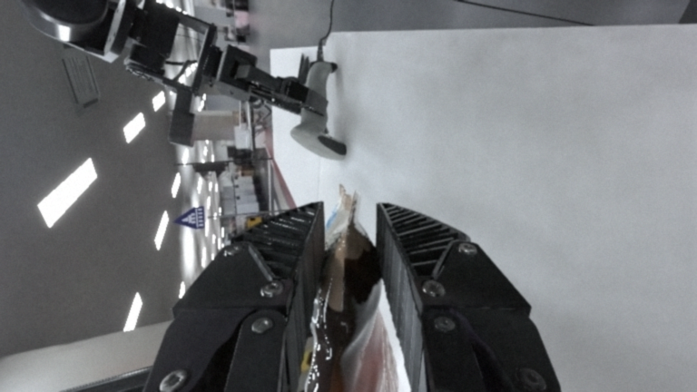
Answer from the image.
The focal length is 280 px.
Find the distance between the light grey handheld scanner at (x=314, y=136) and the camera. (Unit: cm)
45.2 cm.
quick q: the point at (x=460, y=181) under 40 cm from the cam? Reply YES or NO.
YES.
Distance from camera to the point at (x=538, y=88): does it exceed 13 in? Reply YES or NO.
NO.
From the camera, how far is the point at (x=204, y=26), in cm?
Close to 39.8 cm.
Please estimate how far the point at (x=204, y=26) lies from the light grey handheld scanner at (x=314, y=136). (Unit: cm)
Looks like 21.7 cm.
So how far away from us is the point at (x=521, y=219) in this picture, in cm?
Close to 19.3 cm.
